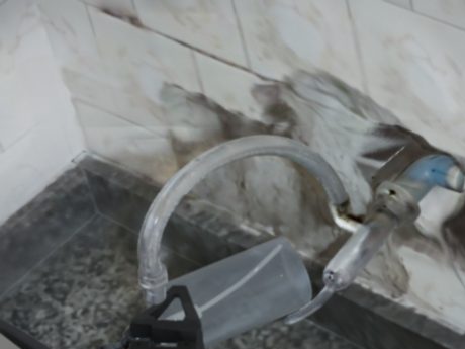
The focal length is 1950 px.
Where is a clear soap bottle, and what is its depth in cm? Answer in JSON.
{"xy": [246, 284], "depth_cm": 188.7}
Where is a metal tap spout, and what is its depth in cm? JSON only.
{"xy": [217, 156], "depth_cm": 174.0}
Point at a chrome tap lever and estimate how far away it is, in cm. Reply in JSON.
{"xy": [333, 286], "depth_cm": 188.3}
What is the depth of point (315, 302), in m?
1.90
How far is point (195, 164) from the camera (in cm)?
172.5
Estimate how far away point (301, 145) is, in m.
1.84
